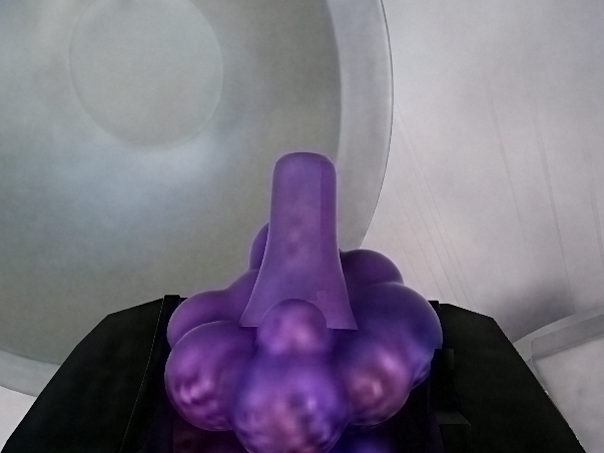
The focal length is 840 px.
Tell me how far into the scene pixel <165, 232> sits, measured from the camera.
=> 25.2 centimeters
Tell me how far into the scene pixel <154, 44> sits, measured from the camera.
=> 24.8 centimeters
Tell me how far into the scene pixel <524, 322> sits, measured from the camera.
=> 18.6 centimeters
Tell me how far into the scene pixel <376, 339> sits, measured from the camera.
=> 10.6 centimeters
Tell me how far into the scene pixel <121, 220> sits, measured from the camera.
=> 25.6 centimeters
